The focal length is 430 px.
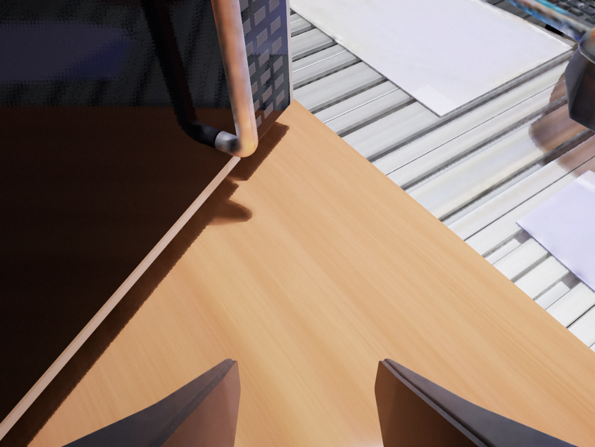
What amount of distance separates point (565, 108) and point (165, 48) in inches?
15.65

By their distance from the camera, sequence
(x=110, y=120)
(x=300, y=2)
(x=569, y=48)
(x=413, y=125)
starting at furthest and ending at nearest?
(x=300, y=2)
(x=569, y=48)
(x=413, y=125)
(x=110, y=120)

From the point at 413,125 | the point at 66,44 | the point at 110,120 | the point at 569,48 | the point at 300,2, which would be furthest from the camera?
the point at 300,2

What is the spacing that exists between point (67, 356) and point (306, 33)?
44.0cm

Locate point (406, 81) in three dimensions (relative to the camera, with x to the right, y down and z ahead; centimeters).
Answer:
(11.7, -15.2, 46.2)

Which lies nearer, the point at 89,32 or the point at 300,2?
the point at 89,32

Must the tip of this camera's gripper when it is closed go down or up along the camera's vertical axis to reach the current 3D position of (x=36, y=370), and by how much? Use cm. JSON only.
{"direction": "down", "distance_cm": 4.5}

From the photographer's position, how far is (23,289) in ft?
0.676

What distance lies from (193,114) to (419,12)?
1.324 feet

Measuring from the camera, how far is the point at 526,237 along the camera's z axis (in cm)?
35.7

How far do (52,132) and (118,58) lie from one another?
0.047m

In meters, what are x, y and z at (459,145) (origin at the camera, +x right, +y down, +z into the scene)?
(0.153, -0.073, 0.405)

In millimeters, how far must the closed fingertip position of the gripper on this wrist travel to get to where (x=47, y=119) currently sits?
158

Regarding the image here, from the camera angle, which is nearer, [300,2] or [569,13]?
[569,13]

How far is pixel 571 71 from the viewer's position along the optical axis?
39.9 centimetres

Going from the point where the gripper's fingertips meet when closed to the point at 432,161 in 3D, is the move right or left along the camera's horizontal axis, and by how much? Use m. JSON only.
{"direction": "right", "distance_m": 0.121}

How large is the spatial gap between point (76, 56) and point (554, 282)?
13.16 inches

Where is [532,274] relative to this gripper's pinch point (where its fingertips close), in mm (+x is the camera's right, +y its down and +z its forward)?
(174, 2, 220)

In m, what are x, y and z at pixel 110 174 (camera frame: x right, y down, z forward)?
(-0.099, -0.026, 0.228)

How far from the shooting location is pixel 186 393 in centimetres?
6.8

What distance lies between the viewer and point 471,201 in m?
0.380

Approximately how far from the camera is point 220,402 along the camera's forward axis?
78 millimetres

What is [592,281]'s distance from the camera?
1.032 feet

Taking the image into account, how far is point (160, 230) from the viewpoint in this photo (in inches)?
11.34

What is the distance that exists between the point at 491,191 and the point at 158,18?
0.307 meters

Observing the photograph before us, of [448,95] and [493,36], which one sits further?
[493,36]

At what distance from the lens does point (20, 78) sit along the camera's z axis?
0.167m
